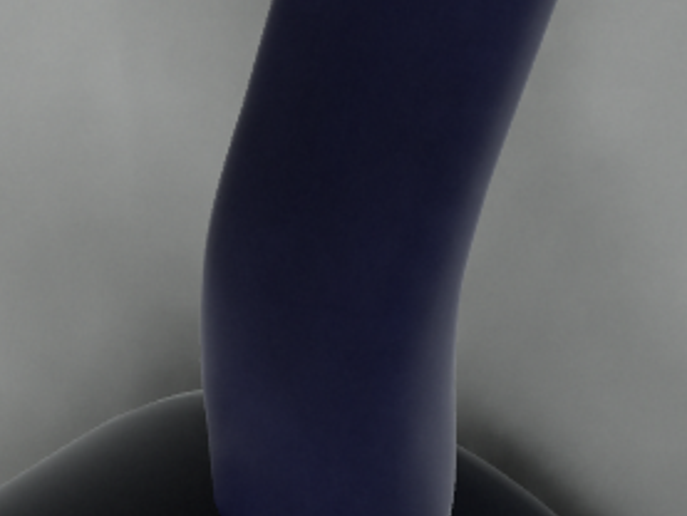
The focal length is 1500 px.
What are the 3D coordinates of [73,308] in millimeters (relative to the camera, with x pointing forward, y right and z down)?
(290, -52, 10)

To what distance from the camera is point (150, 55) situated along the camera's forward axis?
0.257 metres

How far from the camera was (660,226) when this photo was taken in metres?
0.217

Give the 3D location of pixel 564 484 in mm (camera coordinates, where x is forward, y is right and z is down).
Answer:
(242, 35, 36)

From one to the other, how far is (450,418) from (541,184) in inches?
2.93

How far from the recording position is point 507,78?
119mm

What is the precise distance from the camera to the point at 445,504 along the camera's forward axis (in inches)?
6.84

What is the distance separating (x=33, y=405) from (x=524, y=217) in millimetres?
125

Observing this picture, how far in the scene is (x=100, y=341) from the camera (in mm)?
289

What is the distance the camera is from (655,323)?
223 millimetres

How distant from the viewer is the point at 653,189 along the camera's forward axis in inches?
8.47

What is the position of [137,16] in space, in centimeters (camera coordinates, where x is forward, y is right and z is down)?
(25.5, -3.5, -4.2)

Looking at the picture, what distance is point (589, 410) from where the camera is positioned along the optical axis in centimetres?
23.5

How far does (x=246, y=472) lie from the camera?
163mm
